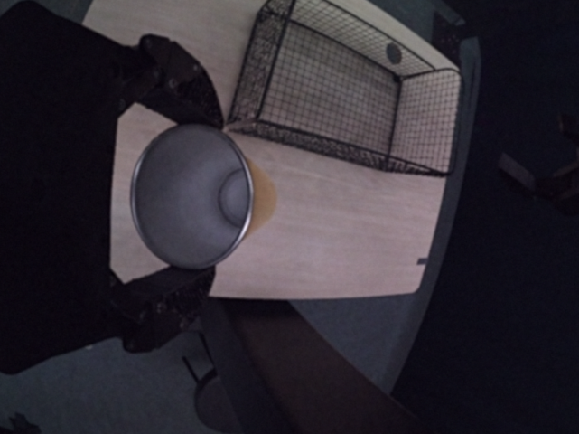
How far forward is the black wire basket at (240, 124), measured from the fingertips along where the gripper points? 124 mm.
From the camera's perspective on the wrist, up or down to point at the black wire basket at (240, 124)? Up.
